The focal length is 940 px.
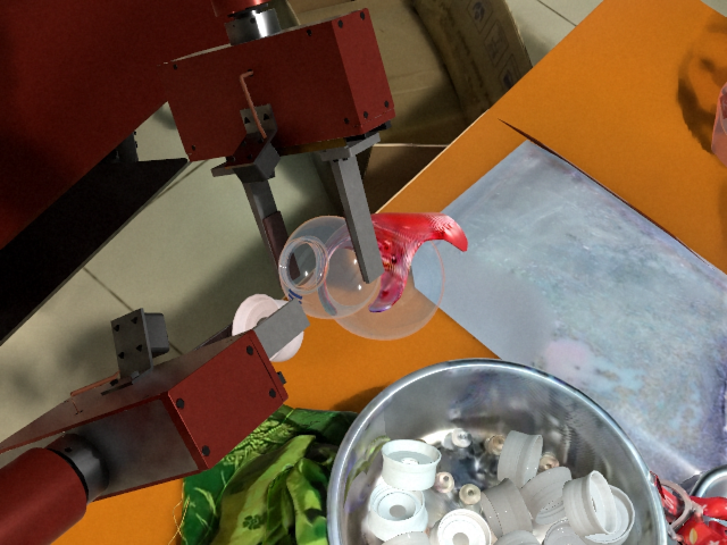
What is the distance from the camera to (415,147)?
110.1 cm

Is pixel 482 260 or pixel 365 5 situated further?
pixel 365 5

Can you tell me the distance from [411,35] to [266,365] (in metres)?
1.035

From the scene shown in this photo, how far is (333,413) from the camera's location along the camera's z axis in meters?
0.747

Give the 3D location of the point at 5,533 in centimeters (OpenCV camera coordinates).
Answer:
(-15.8, 11.5, 41.6)

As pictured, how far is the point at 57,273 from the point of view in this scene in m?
0.992

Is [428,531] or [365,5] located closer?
[428,531]

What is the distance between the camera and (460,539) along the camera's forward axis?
0.738 meters

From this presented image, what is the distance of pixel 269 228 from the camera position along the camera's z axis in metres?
0.700

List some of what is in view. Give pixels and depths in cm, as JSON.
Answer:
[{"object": "clear bottle", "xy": [324, 263], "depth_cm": 66.3}, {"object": "red curved sheet", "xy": [409, 228], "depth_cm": 72.0}]

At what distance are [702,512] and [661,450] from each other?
0.081 meters

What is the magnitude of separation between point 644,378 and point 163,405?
514 millimetres

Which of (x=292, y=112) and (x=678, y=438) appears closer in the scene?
(x=292, y=112)

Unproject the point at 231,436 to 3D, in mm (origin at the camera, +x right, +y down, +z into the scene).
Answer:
(-64, 80, 458)

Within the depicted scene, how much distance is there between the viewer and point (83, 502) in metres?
0.456

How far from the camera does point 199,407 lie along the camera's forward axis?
0.448m

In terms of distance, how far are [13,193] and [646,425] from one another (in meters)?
0.608

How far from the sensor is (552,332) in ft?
2.746
